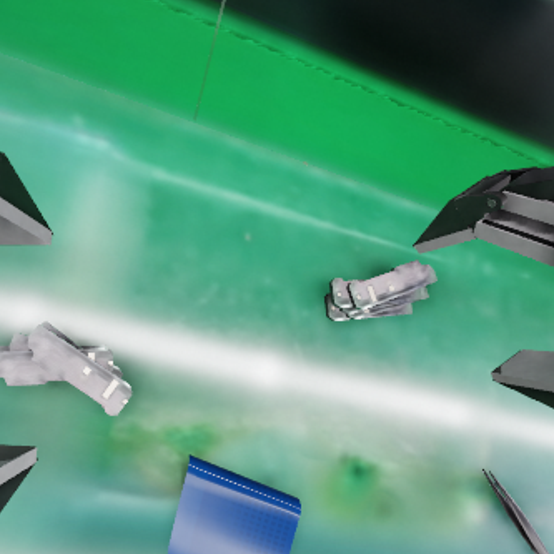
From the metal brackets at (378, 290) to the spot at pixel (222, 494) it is 7.3 inches.
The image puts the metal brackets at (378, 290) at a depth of 10.8 inches.
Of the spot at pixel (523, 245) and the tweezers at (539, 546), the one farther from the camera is the tweezers at (539, 546).
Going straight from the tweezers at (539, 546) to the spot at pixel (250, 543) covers 10.1 inches.
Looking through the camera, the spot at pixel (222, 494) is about 8.1 inches away.
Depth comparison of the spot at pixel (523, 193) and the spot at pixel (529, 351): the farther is the spot at pixel (529, 351).
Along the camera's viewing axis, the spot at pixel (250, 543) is 8.3 inches out.
